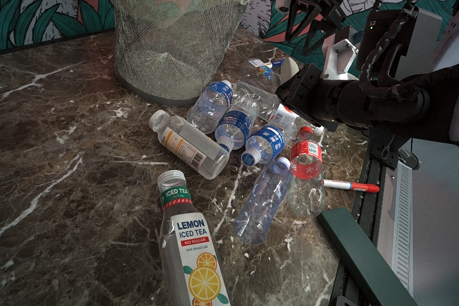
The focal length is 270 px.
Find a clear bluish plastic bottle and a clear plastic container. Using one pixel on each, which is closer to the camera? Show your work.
Clear bluish plastic bottle: at (279, 179), depth ≈ 44.7 cm
Clear plastic container: at (178, 229), depth ≈ 32.1 cm
Compare the depths: 32.1 < 44.7
Answer: clear plastic container
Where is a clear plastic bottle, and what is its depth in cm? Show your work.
Location: (203, 150)
Opposite edges: (156, 118), (222, 169)
Apparent span = √((222 − 156)² + (169 − 118)²) = 83 px
True span ≈ 14.4 cm
Depth = focal length × true span ÷ apparent span = 270 × 14.4 ÷ 83 = 46.8 cm
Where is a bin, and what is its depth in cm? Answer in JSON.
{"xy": [241, 9], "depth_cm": 47.9}
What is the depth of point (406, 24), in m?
0.275
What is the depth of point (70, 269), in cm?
31.3
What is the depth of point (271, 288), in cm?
37.6
